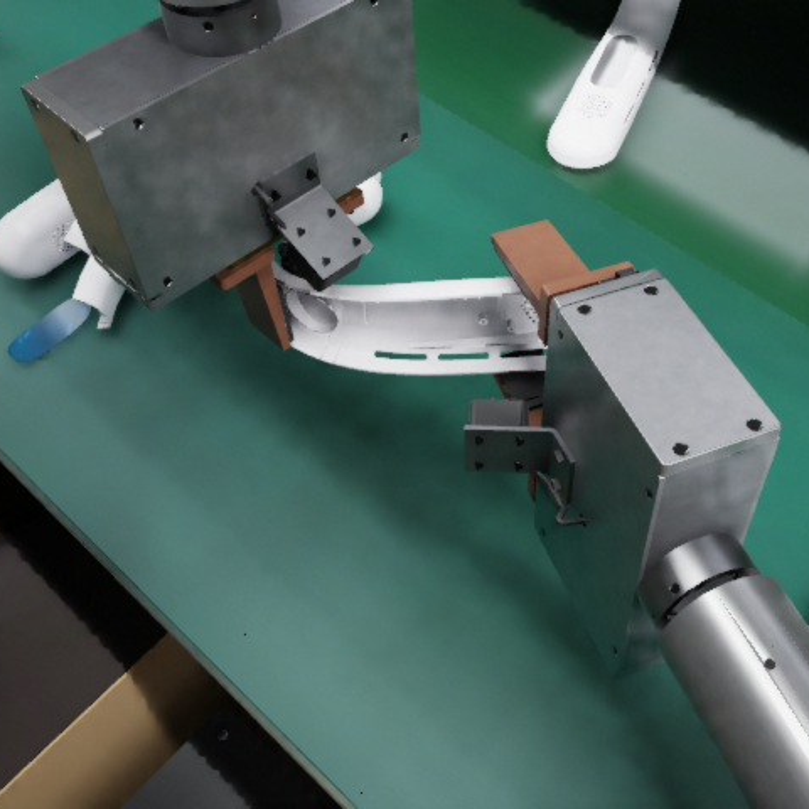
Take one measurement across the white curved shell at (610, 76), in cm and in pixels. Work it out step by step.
Physical span ≈ 4.9 cm
Endpoints: (586, 65), (645, 94)
Apparent span = √((645 - 586)² + (94 - 65)²) = 66 px
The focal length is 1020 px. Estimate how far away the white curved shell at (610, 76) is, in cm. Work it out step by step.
Depth = focal length × physical span / apparent span = 1020 × 4.9 / 66 = 75.7 cm
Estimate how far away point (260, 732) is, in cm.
119.5
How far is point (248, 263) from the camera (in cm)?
42.4
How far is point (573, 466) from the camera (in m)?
0.389
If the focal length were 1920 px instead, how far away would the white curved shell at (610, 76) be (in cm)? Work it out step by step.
Depth = focal length × physical span / apparent span = 1920 × 4.9 / 66 = 142.5 cm
